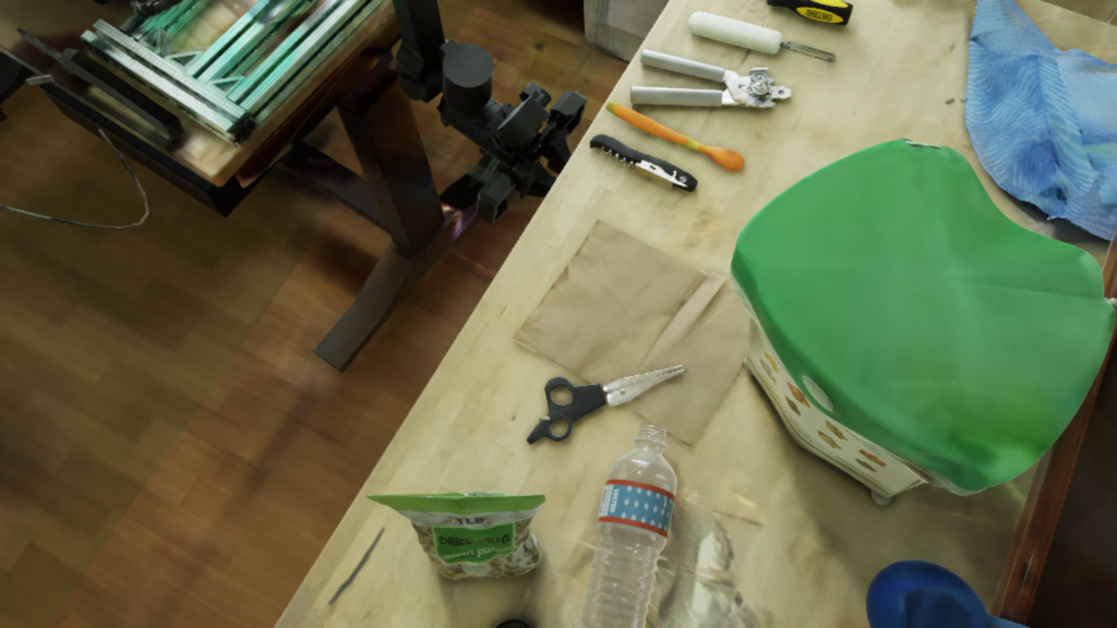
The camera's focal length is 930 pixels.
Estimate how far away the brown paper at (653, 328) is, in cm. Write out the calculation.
Actual span ≈ 20.9 cm
Opposite edges: (560, 272), (734, 377)
Span in the image = √((734 - 560)² + (377 - 272)²) = 203 px
Distance = focal length × actual span / span in the image = 930 × 20.9 / 203 = 95.7 cm
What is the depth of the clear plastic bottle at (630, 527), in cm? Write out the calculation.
Actual span ≈ 6.4 cm
Opposite edges: (596, 520), (668, 535)
Span in the image = √((668 - 596)² + (535 - 520)²) = 74 px
Distance = focal length × actual span / span in the image = 930 × 6.4 / 74 = 80.4 cm
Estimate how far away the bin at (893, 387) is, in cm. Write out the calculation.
Actual span ≈ 27.3 cm
Opposite edges: (762, 207), (1057, 437)
Span in the image = √((1057 - 762)² + (437 - 207)²) = 374 px
Distance = focal length × actual span / span in the image = 930 × 27.3 / 374 = 67.9 cm
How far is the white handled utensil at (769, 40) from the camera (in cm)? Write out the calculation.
Actual span ≈ 17.5 cm
Opposite edges: (688, 20), (835, 57)
Span in the image = √((835 - 688)² + (57 - 20)²) = 152 px
Distance = focal length × actual span / span in the image = 930 × 17.5 / 152 = 107.1 cm
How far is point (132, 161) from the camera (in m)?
2.152
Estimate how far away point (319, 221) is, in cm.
206.2
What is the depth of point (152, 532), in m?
1.794
